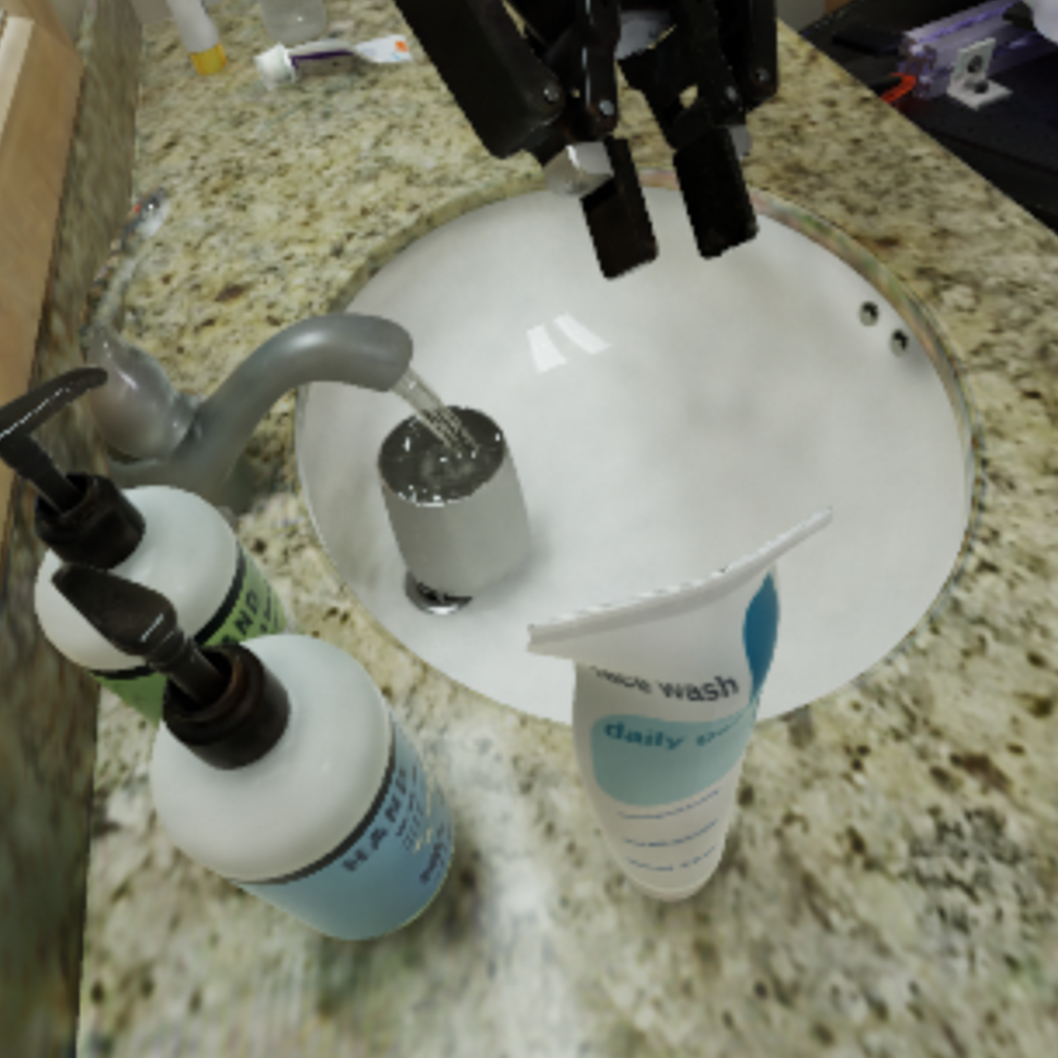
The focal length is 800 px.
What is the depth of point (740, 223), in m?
0.262
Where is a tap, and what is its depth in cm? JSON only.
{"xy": [234, 404], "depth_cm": 39.1}
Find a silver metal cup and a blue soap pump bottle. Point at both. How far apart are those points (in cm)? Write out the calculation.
Silver metal cup: pixel (438, 529), depth ≈ 46.9 cm
Blue soap pump bottle: pixel (348, 799), depth ≈ 20.7 cm
Difference across the image ≈ 6.0 cm
Depth difference = 46.9 − 20.7 = 26.2 cm
Distance = √(difference across the image² + depth difference²) = √(6.0² + 26.2²) = 26.9 cm
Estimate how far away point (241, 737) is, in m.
0.193
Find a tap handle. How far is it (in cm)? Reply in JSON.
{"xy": [143, 417], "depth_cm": 37.3}
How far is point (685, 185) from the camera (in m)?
0.276
